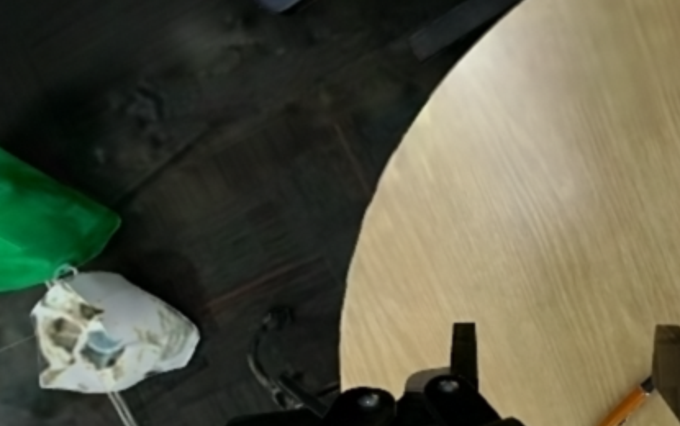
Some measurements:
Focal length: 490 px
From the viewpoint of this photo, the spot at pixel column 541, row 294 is 43 cm away.
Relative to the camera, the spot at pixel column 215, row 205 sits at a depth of 140 cm.
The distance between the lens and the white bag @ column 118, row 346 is 141 cm.
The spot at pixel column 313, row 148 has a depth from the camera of 128 cm.
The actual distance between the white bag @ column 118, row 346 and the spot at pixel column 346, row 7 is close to 103 cm.
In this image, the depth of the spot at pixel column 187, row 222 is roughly 144 cm.
